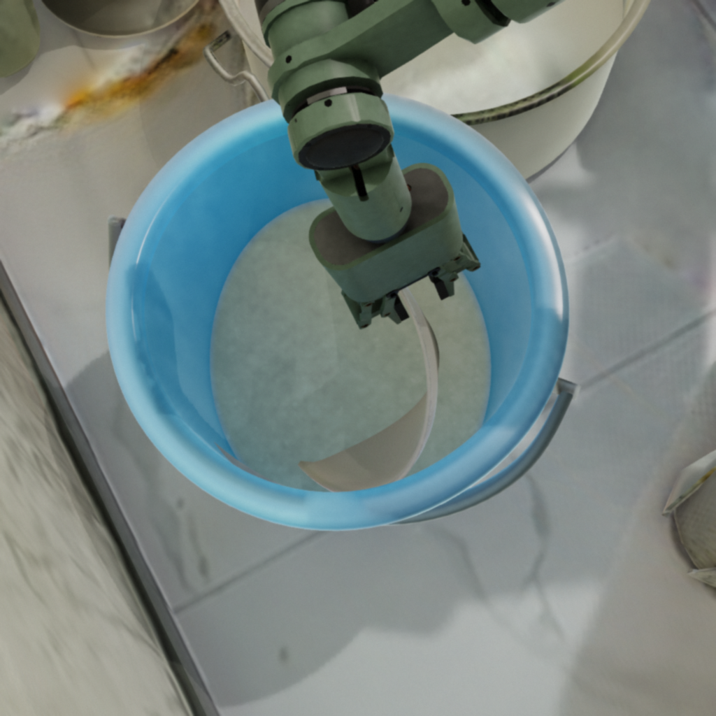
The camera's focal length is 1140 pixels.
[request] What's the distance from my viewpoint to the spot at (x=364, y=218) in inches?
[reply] 27.0 inches
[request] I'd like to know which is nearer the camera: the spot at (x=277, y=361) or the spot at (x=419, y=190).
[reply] The spot at (x=419, y=190)
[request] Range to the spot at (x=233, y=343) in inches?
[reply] 41.0 inches
